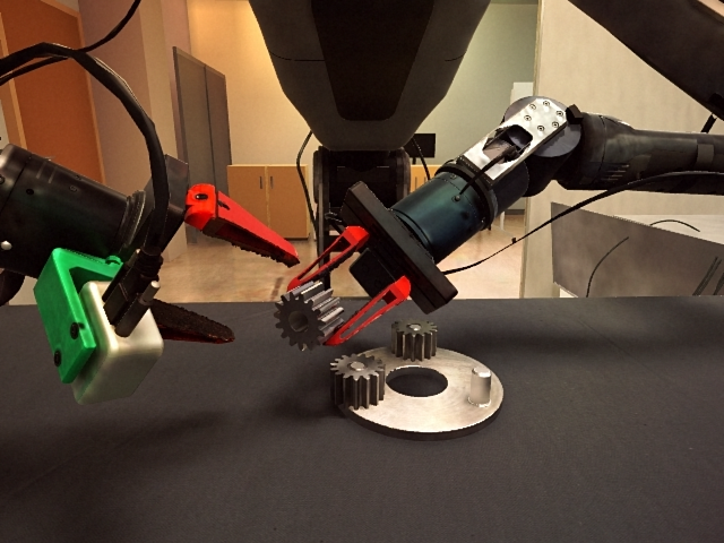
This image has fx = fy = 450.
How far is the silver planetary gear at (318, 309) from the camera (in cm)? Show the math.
Physical span ~ 4.4 cm
Endpoints: (283, 330), (339, 298)
Apparent span = sqrt((339 - 283)**2 + (330 - 298)**2) = 64 px
Depth = focal length * physical span / apparent span = 450 * 4.4 / 64 = 30.9 cm
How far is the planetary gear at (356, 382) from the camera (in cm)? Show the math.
Physical span ~ 4.1 cm
Endpoints: (330, 382), (384, 382)
Apparent span = 384 - 330 = 54 px
Depth = focal length * physical span / apparent span = 450 * 4.1 / 54 = 34.2 cm
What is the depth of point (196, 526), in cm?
24.1
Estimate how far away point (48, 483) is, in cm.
27.1
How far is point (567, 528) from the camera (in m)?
0.239
